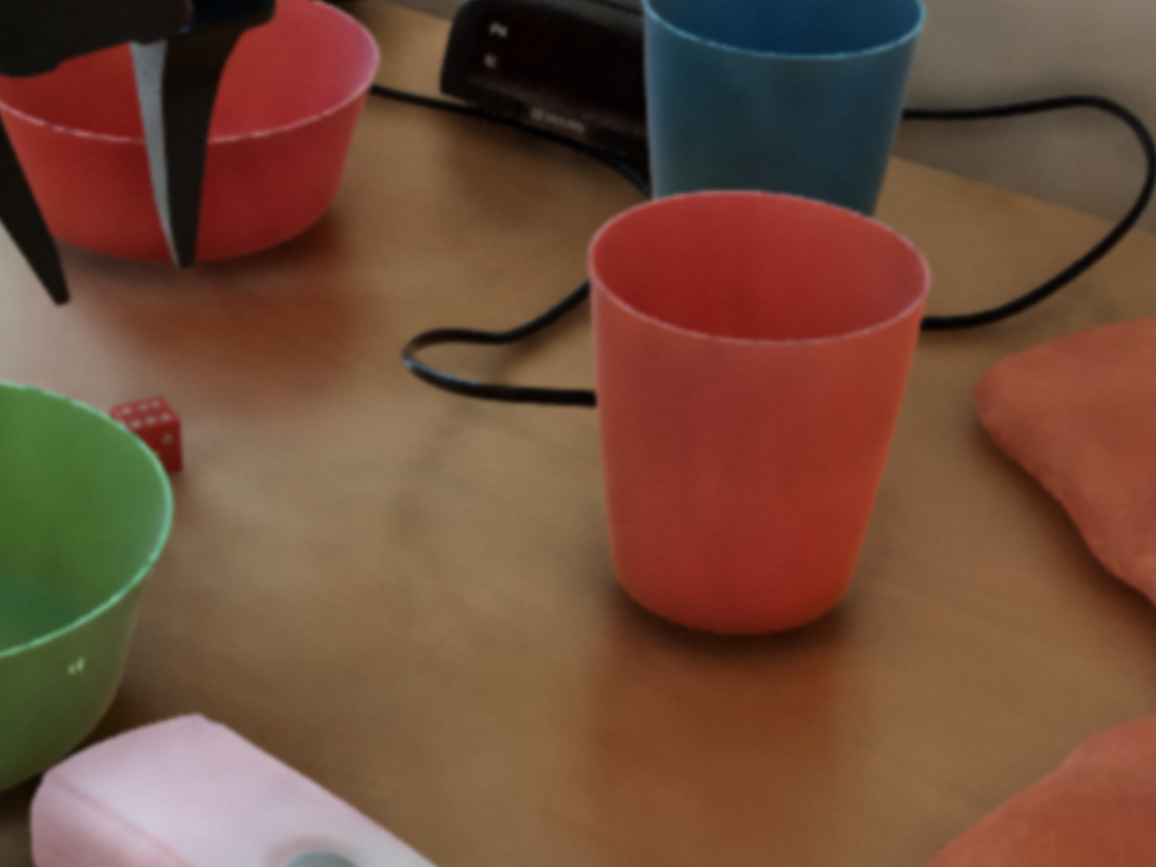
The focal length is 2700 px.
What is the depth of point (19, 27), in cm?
58.3
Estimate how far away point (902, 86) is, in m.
0.730
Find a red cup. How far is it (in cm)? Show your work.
Pixel: (791, 316)
Edge pixels: (758, 190), (758, 633)
Apparent size = 633 − 190 = 443 px
True size ≈ 10.6 cm
Distance = focal length × true size / apparent size = 2700 × 10.6 / 443 = 64.6 cm
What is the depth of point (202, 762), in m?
0.542
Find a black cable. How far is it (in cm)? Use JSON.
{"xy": [998, 314], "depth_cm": 75.7}
